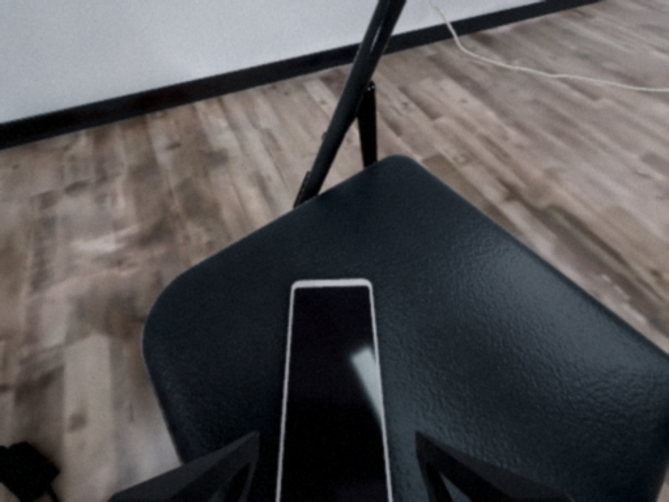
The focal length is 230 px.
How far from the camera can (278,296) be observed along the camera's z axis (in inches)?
8.77

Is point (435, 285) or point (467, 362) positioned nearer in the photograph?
point (467, 362)

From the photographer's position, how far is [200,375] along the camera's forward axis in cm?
19.0

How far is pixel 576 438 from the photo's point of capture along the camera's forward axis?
0.595 ft

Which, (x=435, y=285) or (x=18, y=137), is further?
(x=18, y=137)

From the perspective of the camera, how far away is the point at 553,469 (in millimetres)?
172

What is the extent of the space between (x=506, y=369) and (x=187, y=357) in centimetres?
27.6

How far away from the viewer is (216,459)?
0.09 metres

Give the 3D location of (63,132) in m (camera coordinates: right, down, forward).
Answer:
(-1.068, -0.466, 0.905)

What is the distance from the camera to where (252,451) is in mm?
120

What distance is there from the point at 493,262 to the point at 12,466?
920mm

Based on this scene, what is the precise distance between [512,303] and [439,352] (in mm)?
96

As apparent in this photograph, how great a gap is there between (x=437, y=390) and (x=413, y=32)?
5.492ft

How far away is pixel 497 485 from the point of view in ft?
0.23

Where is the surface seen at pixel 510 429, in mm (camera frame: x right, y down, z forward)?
(139, 141, 181)

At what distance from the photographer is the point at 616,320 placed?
0.23m

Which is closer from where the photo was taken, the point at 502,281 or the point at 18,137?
the point at 502,281
